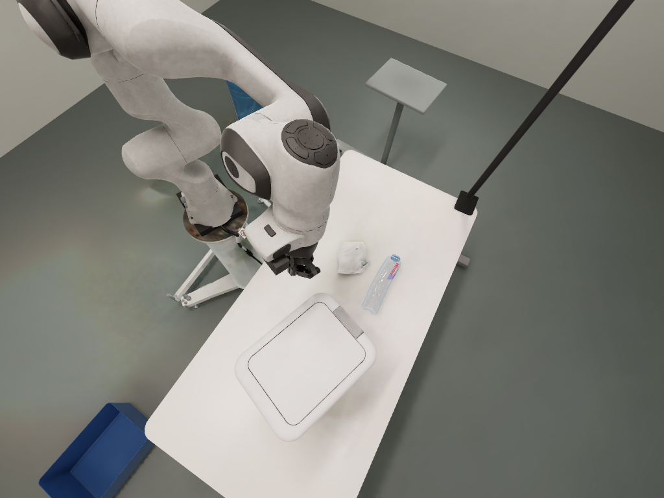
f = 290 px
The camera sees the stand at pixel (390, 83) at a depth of 1.492 m.
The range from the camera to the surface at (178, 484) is 1.359 m.
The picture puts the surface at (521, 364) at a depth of 1.641 m.
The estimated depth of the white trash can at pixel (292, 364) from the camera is 0.584 m.
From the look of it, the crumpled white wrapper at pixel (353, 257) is 1.018 m from the camera.
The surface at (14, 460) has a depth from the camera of 1.371 m.
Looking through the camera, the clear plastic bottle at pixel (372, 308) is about 0.924 m away.
